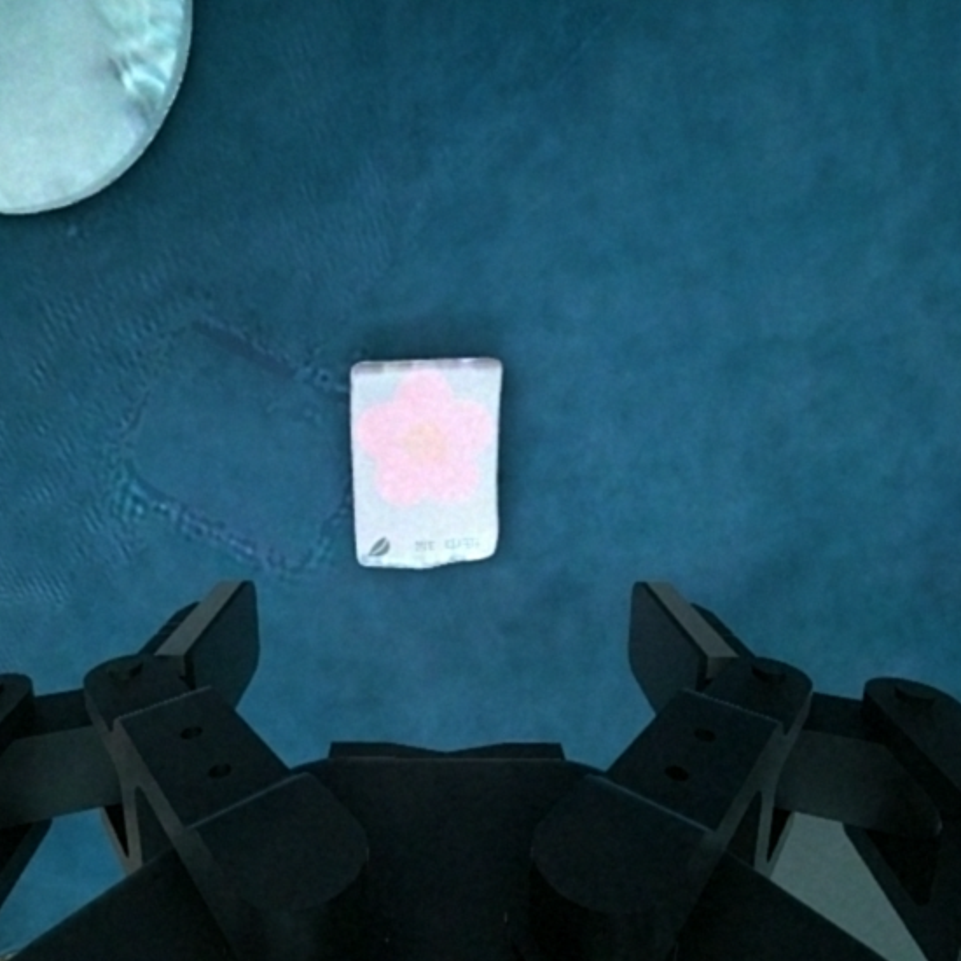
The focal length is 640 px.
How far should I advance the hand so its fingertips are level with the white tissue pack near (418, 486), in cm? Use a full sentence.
Counting only the direction the gripper points, the white tissue pack near (418, 486) is ahead of the jaw tips by 9.4 centimeters.

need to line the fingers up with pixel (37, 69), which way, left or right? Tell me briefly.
Pixel (37, 69) lies to the gripper's left.

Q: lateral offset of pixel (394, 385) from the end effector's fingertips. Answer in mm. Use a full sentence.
Taken left-right from the claw, pixel (394, 385) is located 18 millimeters left.

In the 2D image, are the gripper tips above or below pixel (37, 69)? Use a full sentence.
In the 2D image, the gripper tips are below pixel (37, 69).

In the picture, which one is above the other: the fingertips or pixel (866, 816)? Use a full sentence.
In the picture, the fingertips are above pixel (866, 816).

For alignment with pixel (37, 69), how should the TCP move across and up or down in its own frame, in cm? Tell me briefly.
Go 13.2 centimeters left and 14.8 centimeters up.

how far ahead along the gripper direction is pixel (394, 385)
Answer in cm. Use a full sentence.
For the fingertips to be even with pixel (394, 385), the arm must advance 9.5 centimeters.

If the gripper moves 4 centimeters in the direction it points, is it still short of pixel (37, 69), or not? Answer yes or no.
yes

